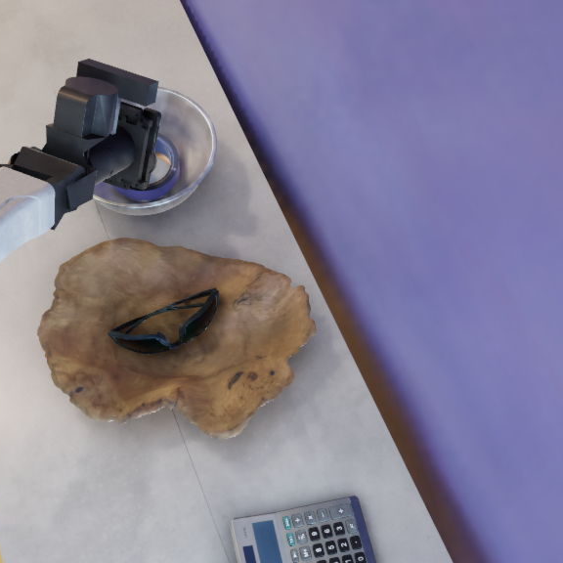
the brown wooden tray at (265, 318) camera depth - 111 cm
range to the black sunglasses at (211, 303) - 109 cm
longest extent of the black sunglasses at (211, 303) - 12 cm
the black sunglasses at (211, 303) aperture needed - 5 cm
